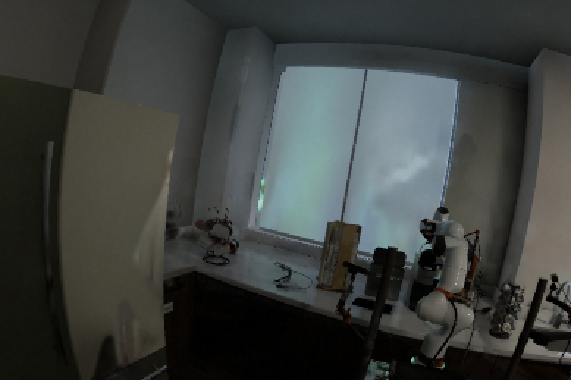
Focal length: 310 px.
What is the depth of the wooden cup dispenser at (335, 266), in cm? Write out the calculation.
Real size ~ 47.9 cm
Edge pixels: (330, 291), (345, 223)
Size in pixels = sqrt((345 - 330)**2 + (291 - 223)**2) = 70 px
Depth = focal length * real size / size in pixels = 310 * 47.9 / 70 = 212.1 cm
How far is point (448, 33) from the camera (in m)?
2.002
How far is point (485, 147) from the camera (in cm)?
231.8
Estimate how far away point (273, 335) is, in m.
1.878
